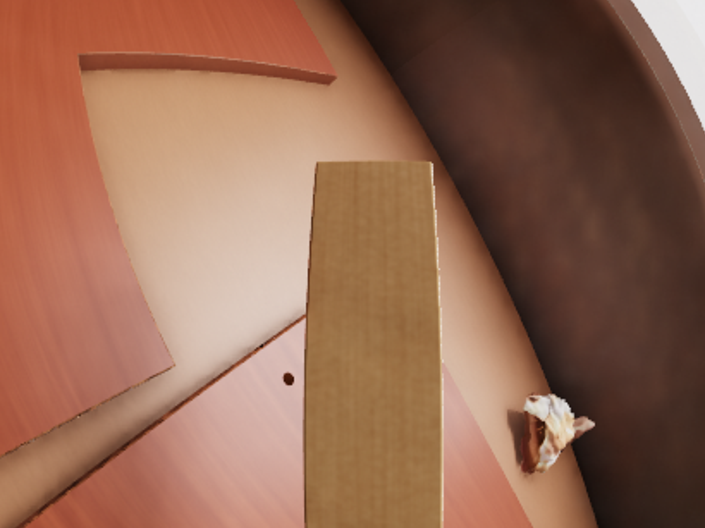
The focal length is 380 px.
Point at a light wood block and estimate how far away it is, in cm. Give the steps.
Position in the image: (358, 289)
Edge pixels: (303, 413), (443, 413)
Apparent size = 443 - 303 = 140 px
Actual size ≈ 3.8 cm
Distance = focal length * actual size / apparent size = 380 * 3.8 / 140 = 10.3 cm
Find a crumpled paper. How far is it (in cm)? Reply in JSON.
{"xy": [542, 446], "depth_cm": 41.4}
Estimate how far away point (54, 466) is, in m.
0.118
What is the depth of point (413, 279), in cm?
11.0
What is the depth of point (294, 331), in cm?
23.1
